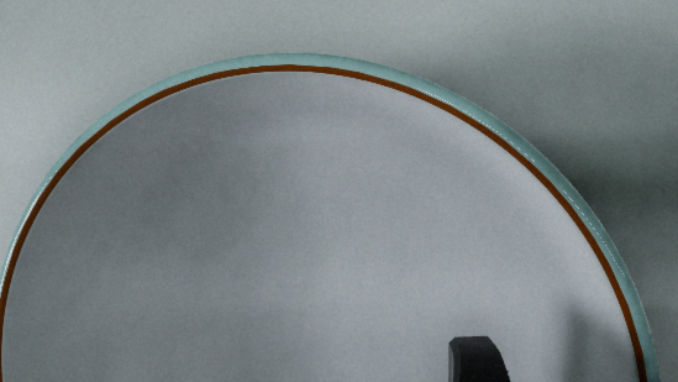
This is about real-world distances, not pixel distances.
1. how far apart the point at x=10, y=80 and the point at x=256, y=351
98 mm
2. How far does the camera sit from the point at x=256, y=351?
161 mm
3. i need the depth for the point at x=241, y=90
123 mm
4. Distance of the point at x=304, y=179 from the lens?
146 mm
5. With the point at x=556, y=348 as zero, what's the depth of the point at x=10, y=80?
42 mm
